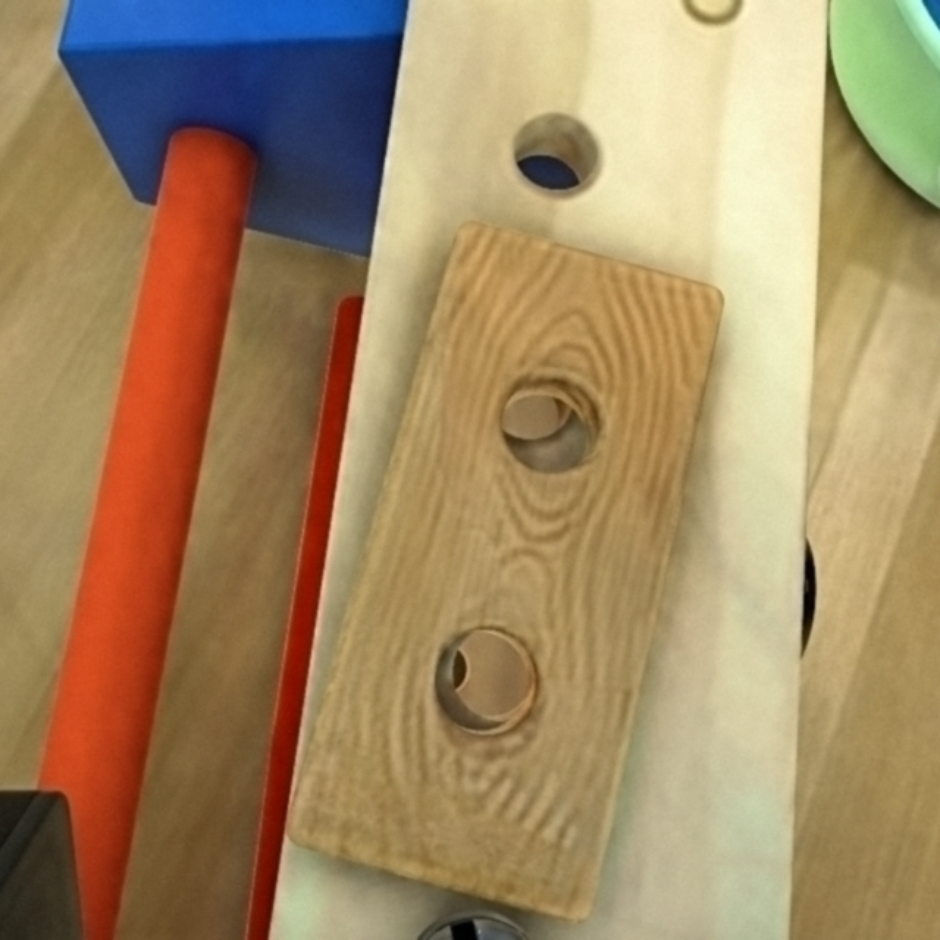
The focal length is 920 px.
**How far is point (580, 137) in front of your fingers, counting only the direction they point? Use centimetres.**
about 9.7cm

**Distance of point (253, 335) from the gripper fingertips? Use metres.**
about 0.211m

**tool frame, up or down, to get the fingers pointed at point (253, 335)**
up

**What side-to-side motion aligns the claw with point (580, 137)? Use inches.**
0.7in to the right

